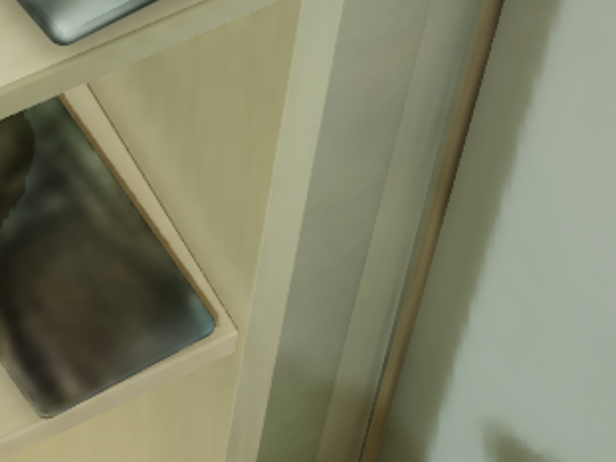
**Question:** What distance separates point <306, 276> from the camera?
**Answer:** 2.14 meters.

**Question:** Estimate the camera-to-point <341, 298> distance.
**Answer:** 2.20 meters.

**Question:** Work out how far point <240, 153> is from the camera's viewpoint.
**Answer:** 1.26 meters.

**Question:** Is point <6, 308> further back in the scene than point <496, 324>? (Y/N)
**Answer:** N.

